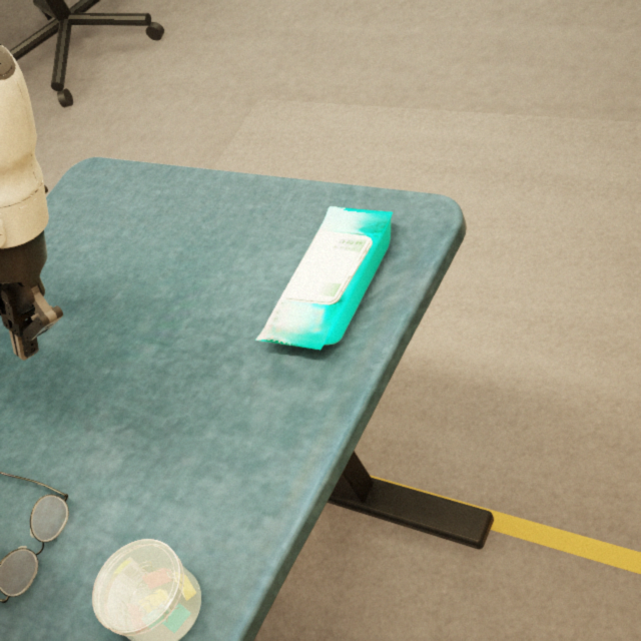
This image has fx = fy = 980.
> what is distance of the eyeglasses at (13, 564) to the camera
In mm, please. Use a full sentence.
The distance from the camera to the eyeglasses at (13, 564) comes out to 1095 mm.
> Estimate the distance that separates the eyeglasses at (13, 564) and the spot at (71, 556). In mm, please. Use a full sentence.
The actual distance between the eyeglasses at (13, 564) and the spot at (71, 556) is close to 64 mm.
> Need depth of the spot at (343, 301) from the camera. In mm, please. Use a full sentence.
Along the camera's viewing axis, the spot at (343, 301) is 1161 mm out.
> Would the spot at (69, 206) be farther from the viewpoint than the spot at (299, 355)?
yep
> Which one's nearer, the spot at (149, 358) or the spot at (36, 623)? Use a full sentence.
Of the spot at (149, 358) and the spot at (36, 623), the one in front from the camera's view is the spot at (36, 623).
> If you stretched a string from the spot at (149, 358) straight to the spot at (299, 355), how long would it be? In mm, please. Use a full sentence.
Between the spot at (149, 358) and the spot at (299, 355), the distance is 213 mm.
